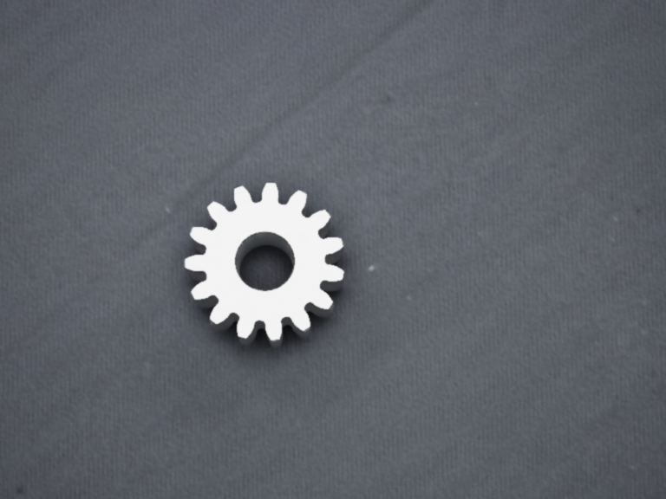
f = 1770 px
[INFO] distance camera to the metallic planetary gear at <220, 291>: 461 mm.
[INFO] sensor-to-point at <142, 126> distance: 492 mm.
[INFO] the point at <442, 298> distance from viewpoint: 488 mm.
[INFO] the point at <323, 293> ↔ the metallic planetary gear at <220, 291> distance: 27 mm.
